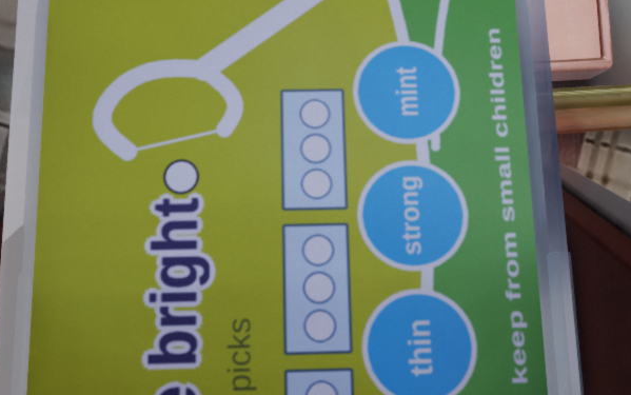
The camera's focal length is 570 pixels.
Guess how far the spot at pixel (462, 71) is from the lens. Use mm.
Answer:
55 mm, roughly.
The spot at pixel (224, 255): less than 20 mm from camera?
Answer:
no
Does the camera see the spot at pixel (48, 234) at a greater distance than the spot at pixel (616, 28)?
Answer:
no
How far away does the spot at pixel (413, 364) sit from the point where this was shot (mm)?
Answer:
Close to 51 mm.
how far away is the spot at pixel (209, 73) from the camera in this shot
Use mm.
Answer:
55 mm, roughly.
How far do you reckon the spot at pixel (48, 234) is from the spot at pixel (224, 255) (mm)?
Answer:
It's about 16 mm.
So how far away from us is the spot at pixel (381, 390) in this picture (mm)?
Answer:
Depth: 50 mm.
